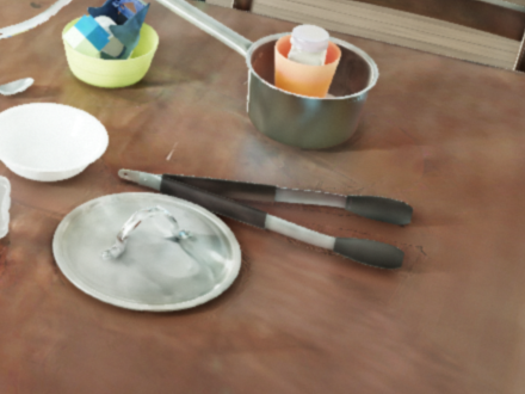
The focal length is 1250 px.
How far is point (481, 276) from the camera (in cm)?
128.8
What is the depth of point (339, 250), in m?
1.289
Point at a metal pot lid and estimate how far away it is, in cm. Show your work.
Location: (168, 251)
Opposite edges: (53, 251), (241, 251)
Size in pixels = 241 - 53 = 188 px
True size ≈ 19.2 cm
Depth = focal length * true size / size in pixels = 1250 * 19.2 / 188 = 127.7 cm
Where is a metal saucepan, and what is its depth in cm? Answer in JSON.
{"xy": [326, 118], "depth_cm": 141.7}
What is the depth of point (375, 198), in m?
1.339
